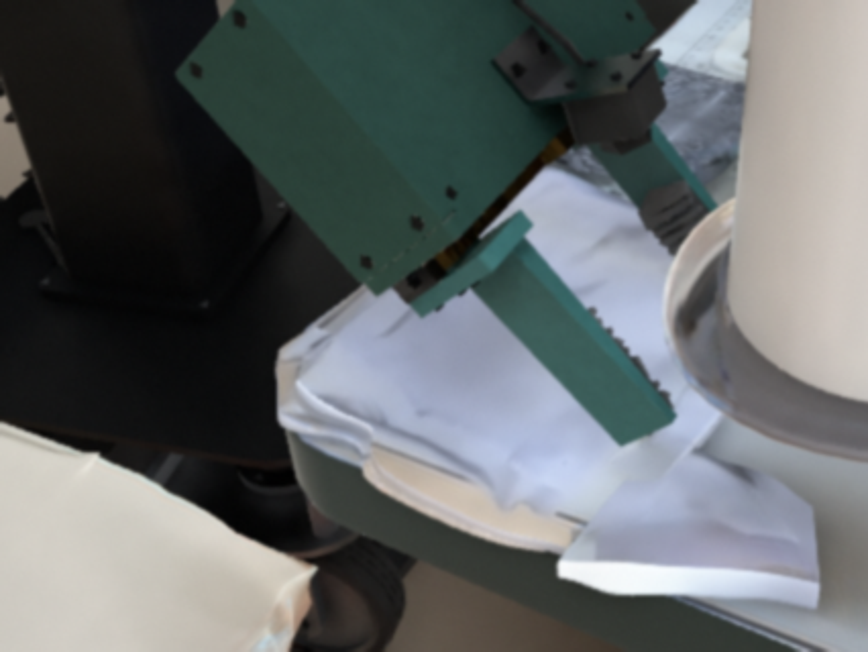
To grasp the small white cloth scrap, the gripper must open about 7.5 cm.
